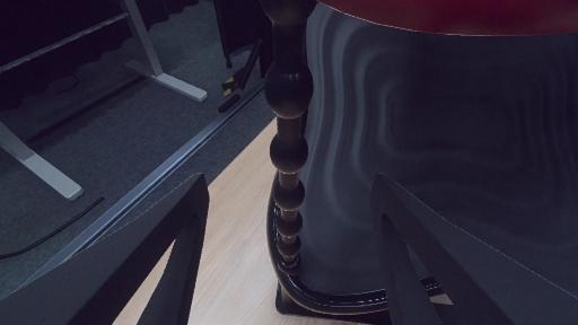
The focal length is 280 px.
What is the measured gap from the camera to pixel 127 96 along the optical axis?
1.608m

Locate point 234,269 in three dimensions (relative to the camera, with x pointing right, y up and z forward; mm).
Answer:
(-61, -119, 313)

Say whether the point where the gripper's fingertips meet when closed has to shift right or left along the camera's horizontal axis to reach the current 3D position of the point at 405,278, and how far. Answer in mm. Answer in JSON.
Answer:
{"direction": "right", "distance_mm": 37}

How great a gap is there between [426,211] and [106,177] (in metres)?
1.444

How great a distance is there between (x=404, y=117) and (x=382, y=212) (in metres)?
0.166

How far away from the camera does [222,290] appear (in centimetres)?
29.9

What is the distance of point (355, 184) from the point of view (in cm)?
22.7

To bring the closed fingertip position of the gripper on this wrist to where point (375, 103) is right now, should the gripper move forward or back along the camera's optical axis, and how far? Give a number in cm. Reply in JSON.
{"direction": "forward", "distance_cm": 13.5}

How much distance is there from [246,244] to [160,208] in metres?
0.268

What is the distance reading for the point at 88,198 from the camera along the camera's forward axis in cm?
118.0

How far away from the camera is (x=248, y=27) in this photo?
5.893ft

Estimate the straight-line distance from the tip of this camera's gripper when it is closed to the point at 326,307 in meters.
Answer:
0.130

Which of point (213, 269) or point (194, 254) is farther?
point (213, 269)

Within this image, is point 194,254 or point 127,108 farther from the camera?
point 127,108

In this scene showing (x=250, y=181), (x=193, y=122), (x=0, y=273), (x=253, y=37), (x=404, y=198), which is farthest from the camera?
(x=253, y=37)

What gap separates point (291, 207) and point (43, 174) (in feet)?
4.949

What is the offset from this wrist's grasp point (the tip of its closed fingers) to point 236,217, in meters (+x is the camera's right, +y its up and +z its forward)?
(-0.066, -0.060, 0.246)

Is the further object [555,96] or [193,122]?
[193,122]

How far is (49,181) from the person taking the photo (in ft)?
3.891

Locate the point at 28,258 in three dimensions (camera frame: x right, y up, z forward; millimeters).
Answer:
(-940, -349, 1017)

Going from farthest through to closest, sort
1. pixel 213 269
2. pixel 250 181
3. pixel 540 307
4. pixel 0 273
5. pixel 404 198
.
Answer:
pixel 0 273
pixel 250 181
pixel 213 269
pixel 404 198
pixel 540 307

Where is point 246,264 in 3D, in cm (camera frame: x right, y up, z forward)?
(-4.8, -11.5, 31.7)

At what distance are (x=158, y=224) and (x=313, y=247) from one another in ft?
0.528

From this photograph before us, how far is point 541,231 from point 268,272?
0.800 feet

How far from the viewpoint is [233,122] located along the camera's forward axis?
4.825 feet

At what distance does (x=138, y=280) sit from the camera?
62 mm

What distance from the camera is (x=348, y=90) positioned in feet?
0.809
